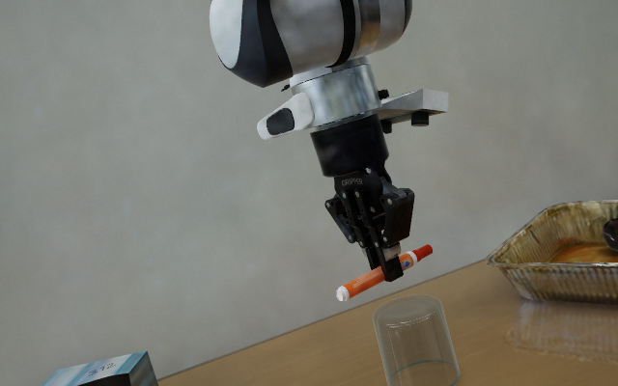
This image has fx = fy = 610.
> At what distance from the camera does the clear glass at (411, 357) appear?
64.4 cm
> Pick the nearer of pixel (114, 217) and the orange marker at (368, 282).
the orange marker at (368, 282)
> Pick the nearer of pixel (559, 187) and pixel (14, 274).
pixel (14, 274)
